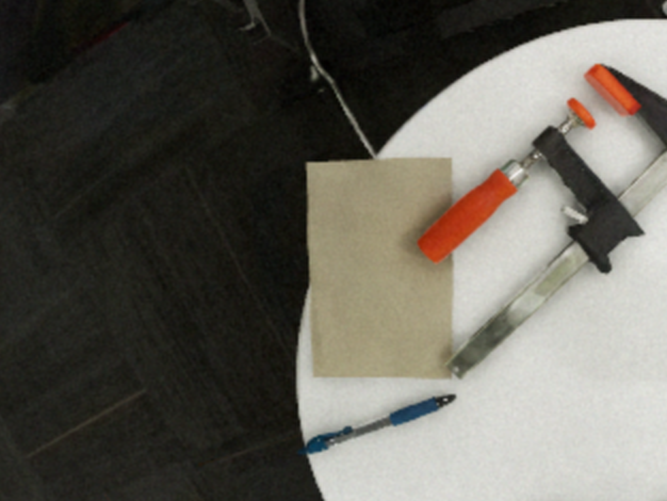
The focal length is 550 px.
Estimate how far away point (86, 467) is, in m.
1.41
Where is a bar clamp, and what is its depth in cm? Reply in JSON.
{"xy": [593, 244], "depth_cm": 36.4}
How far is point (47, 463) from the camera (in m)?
1.43
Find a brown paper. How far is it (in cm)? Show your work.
Location: (391, 205)
Opposite edges: (380, 157), (380, 377)
Size in the image = 377 - 157 = 220 px
True size ≈ 16.6 cm
Distance = focal length * true size / size in the image = 550 * 16.6 / 220 = 41.5 cm
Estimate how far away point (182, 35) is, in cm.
105.4
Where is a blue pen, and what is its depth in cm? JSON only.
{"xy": [361, 431], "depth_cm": 43.1}
